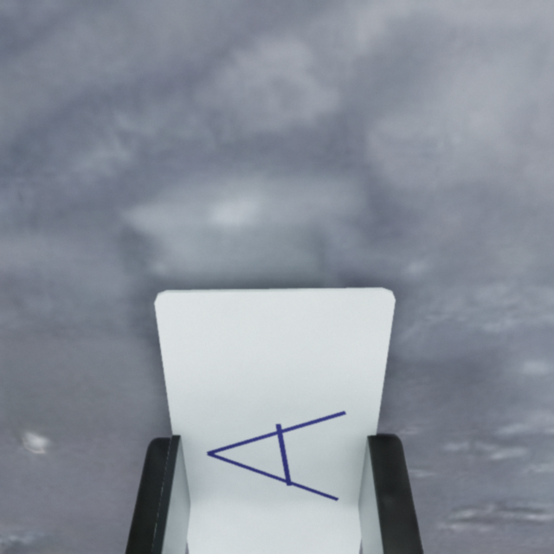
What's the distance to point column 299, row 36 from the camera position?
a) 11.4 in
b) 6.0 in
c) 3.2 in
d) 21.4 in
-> c
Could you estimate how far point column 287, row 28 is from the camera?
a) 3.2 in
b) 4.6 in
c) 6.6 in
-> a
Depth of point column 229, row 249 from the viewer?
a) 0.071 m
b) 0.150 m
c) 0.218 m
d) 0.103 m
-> d
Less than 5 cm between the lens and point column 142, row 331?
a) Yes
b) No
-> b
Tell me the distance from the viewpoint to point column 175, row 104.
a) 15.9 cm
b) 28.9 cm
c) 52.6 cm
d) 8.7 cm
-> d
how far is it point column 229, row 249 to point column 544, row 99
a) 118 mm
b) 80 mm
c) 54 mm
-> c
